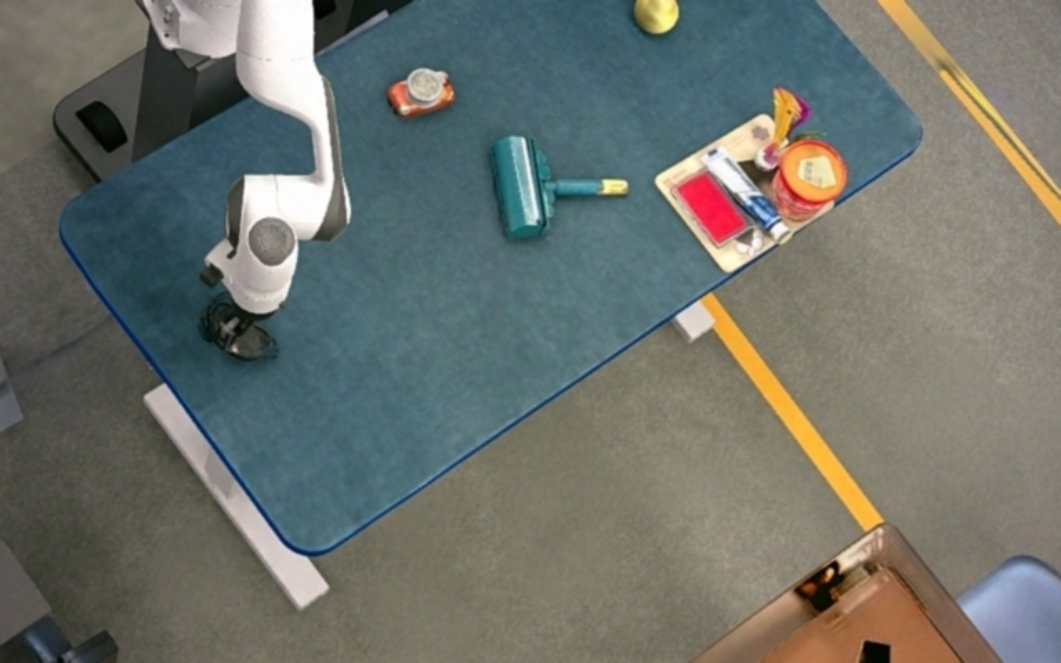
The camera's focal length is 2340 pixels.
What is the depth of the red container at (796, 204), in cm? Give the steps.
Actual size ≈ 9.2 cm
Opposite edges: (769, 186), (812, 216)
Apparent size = √((812 - 769)² + (216 - 186)²) = 52 px
Depth = focal length · actual size / apparent size = 2340 · 9.2 / 52 = 414.0 cm
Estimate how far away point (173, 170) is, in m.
3.852
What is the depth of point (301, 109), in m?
3.382
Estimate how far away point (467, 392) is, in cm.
381.1
